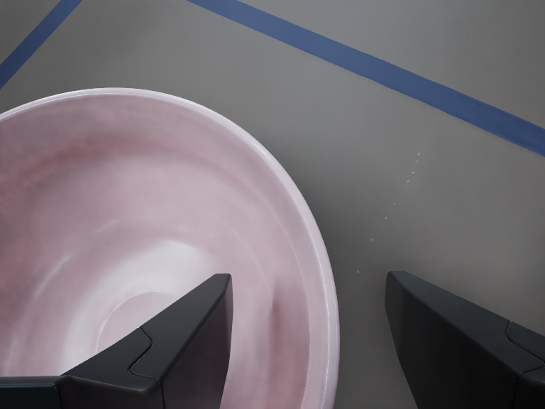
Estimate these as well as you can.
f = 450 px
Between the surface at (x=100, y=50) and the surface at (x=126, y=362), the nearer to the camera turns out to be the surface at (x=126, y=362).
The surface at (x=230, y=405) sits 13.0 centimeters from the camera.
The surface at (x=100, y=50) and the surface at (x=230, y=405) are 15.5 centimeters apart.
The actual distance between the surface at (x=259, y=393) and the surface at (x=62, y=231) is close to 8.1 centimeters.
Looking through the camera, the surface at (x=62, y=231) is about 14.7 centimeters away.
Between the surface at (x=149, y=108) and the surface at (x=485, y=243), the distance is 11.0 centimeters.
